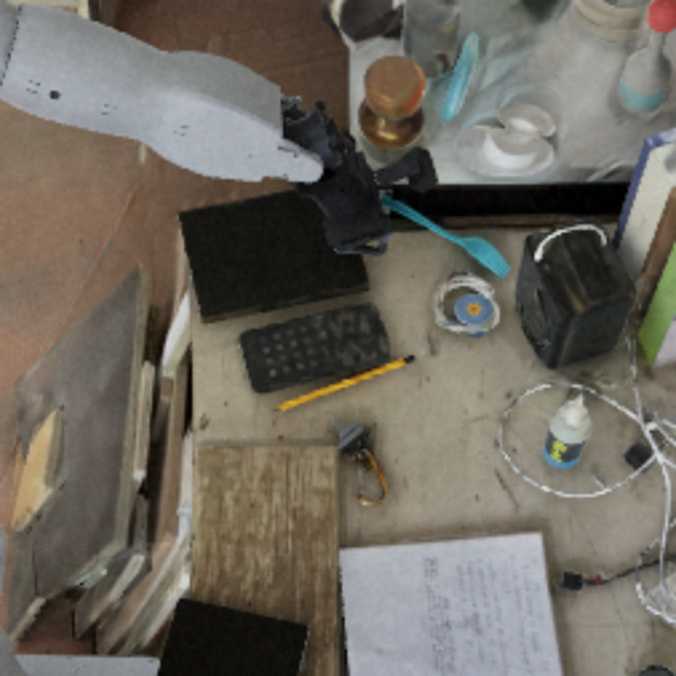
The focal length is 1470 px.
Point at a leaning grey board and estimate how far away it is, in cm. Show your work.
Pixel: (108, 471)
Endpoints: (72, 587), (84, 318)
Span in the image = √((84 - 72)² + (587 - 318)²) = 269 px
Real span ≈ 43.3 cm
Depth = focal length · real span / span in the image = 1470 · 43.3 / 269 = 236.6 cm
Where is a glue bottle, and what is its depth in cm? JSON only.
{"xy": [567, 450], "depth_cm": 159.5}
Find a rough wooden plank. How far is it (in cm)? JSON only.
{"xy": [281, 509], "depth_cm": 161.0}
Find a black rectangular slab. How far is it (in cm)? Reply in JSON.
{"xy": [239, 239], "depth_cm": 175.7}
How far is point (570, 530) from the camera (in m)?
1.615
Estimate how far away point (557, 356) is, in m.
1.666
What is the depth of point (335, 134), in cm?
152.0
